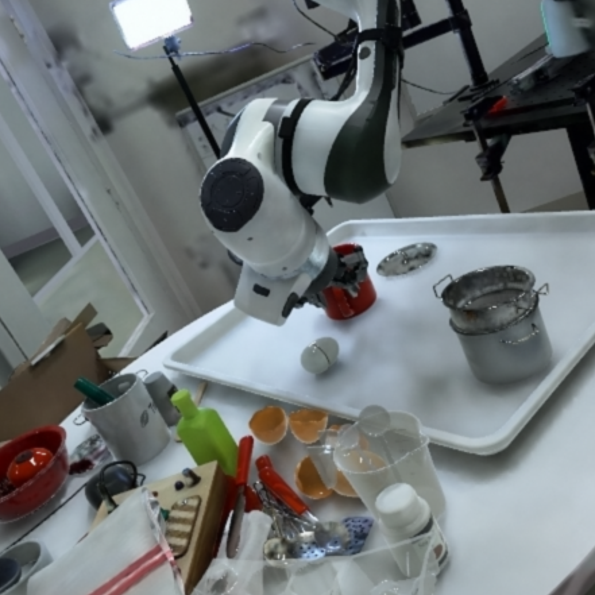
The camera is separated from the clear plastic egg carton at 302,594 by 0.629 metres.
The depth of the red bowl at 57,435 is 1.065 metres.
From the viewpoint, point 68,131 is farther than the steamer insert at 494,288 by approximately 1.838 metres.
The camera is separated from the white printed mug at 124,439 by 0.968 metres.
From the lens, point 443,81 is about 2.581 metres away.
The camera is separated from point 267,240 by 0.744 metres.
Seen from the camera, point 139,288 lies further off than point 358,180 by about 2.053 metres.
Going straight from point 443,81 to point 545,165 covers 0.475 metres.
